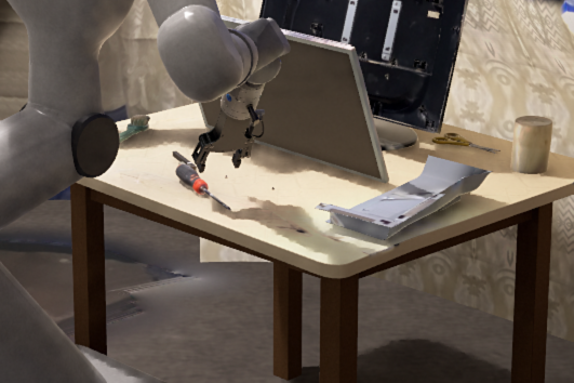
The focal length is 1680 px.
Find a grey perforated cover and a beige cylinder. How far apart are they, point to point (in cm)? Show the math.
Grey perforated cover: pixel (375, 214), depth ≈ 267.4 cm
Beige cylinder: pixel (526, 129), depth ≈ 286.8 cm
Offset in the image plane ≈ 31.2 cm
Depth offset = 286.8 - 267.4 = 19.4 cm
Total distance = √(offset in the image plane² + depth offset²) = √(31.2² + 19.4²) = 36.7 cm
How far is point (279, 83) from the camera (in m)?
2.932
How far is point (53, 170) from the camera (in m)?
2.595
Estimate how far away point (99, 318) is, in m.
3.139
